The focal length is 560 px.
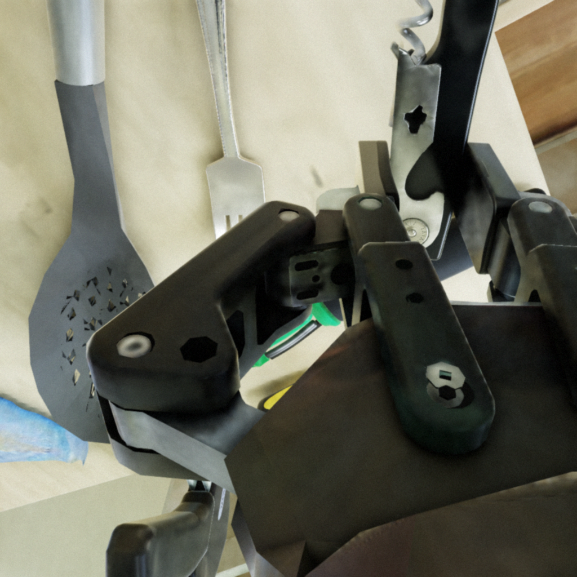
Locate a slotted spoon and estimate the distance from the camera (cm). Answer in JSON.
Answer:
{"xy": [103, 236], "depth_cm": 26.0}

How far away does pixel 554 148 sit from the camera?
1092 millimetres

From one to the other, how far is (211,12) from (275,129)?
5.2 centimetres

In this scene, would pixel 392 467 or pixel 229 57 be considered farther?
pixel 229 57

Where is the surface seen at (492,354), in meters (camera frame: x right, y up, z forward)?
(0.032, -0.011, 0.090)

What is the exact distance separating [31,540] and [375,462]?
31.73 inches

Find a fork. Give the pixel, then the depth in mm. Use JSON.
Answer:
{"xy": [246, 185], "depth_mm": 249}

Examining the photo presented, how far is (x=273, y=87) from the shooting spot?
22.2cm

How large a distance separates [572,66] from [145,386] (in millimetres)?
1191

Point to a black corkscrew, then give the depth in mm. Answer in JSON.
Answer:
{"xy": [443, 118], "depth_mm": 150}

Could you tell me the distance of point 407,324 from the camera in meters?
0.085

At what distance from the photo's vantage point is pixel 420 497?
0.069 m

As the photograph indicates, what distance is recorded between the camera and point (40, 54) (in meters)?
0.223

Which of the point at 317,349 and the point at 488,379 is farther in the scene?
the point at 317,349

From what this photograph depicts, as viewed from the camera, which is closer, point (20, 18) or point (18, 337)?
point (20, 18)

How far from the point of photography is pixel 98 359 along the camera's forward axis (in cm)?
8.5

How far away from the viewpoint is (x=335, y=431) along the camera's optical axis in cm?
7.7

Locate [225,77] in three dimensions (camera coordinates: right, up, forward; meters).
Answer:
(-0.024, 0.080, 0.212)

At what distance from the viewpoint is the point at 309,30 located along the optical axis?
208 millimetres

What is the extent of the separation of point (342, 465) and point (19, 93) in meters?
0.226
